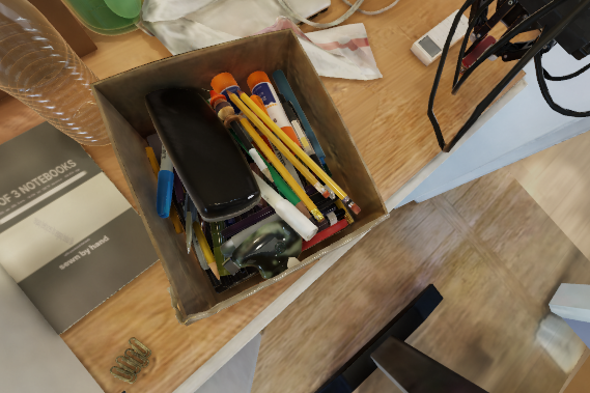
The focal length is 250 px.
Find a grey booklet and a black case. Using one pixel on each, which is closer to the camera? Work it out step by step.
Grey booklet: pixel (38, 170), depth ≈ 28.9 cm
Black case: pixel (181, 120), depth ≈ 23.8 cm
Compare the depths: 23.8 < 28.9
Closer: black case
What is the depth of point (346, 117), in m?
0.380
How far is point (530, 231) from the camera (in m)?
1.281
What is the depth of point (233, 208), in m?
0.220
